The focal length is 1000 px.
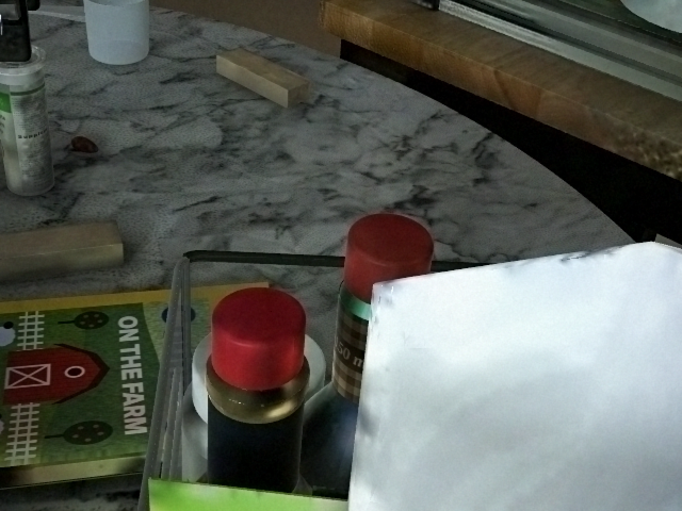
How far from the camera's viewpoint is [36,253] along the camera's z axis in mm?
535

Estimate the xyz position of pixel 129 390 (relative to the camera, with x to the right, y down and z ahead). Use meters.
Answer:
(-0.097, 0.062, 0.460)

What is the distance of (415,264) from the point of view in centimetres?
26.5

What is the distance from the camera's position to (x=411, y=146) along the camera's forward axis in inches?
27.26

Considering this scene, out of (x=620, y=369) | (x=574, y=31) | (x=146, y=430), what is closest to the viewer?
(x=620, y=369)

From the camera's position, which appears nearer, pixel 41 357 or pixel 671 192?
pixel 41 357

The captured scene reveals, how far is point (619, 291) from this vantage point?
0.175m

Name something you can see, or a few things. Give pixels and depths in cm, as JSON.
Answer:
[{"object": "white medicine bottle", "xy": [20, 164], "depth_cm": 59.1}, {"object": "wooden block", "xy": [23, 246], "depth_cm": 53.9}]

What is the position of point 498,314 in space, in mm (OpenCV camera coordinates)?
(29, 11, 186)

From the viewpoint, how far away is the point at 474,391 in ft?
0.628

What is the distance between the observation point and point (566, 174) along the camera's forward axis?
874mm

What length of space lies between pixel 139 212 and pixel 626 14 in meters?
0.517

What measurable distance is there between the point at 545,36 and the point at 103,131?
426 mm

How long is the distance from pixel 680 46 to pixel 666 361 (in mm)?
739

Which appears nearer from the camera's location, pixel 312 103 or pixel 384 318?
pixel 384 318

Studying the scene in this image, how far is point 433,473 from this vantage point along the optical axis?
20.3cm

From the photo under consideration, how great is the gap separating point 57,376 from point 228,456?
23.3cm

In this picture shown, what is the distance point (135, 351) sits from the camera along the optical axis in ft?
1.596
